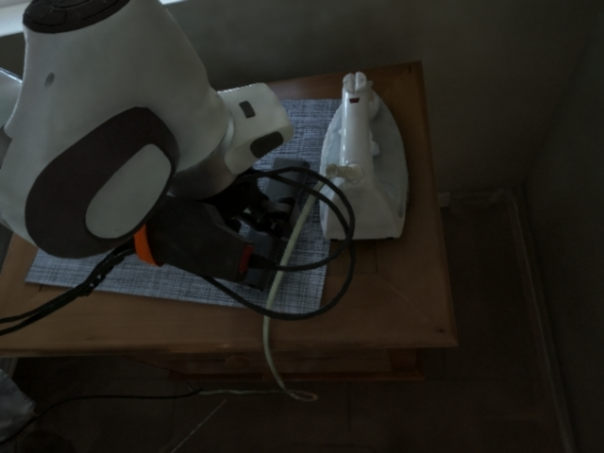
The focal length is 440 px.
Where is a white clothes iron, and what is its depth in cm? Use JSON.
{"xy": [366, 119], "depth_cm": 48.8}
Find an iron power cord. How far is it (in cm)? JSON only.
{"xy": [267, 353], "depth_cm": 52.6}
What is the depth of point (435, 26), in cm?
70.0
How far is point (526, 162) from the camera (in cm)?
103.8
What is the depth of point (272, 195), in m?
0.58
